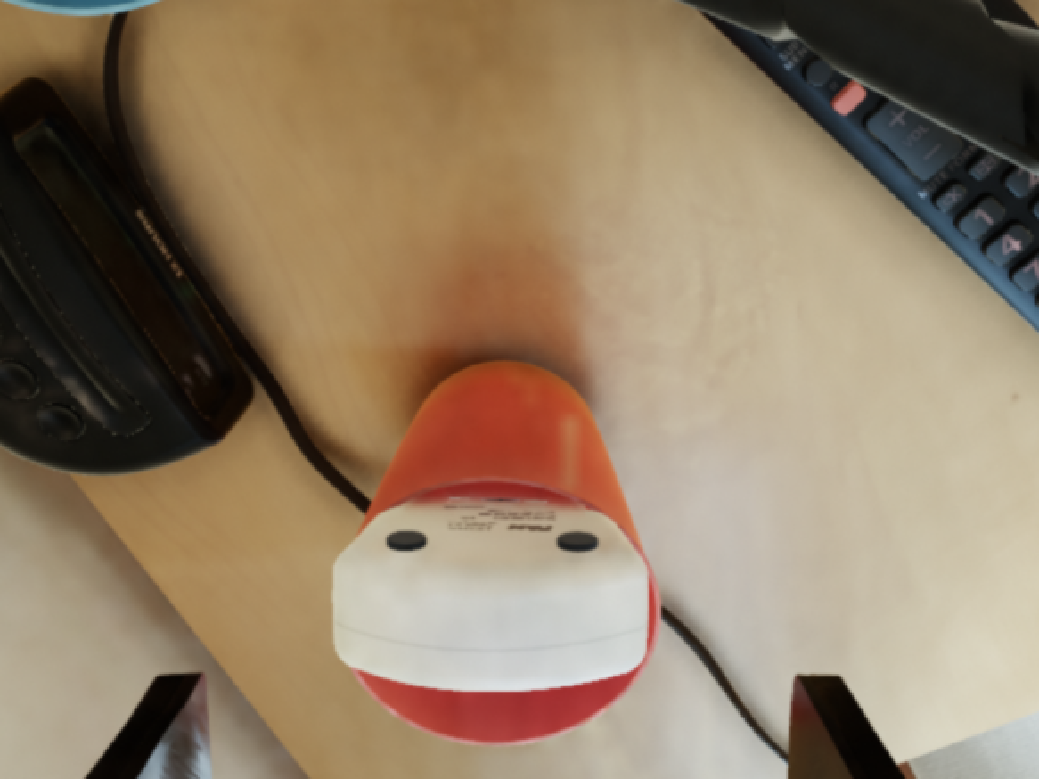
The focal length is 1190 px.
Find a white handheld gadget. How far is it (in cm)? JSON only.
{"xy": [562, 623], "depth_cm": 22.4}
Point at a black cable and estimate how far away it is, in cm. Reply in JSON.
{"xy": [109, 93], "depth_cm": 29.8}
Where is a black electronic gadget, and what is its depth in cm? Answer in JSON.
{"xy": [50, 302], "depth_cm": 28.5}
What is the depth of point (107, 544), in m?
0.401
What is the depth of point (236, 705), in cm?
43.1
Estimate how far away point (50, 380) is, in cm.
29.5
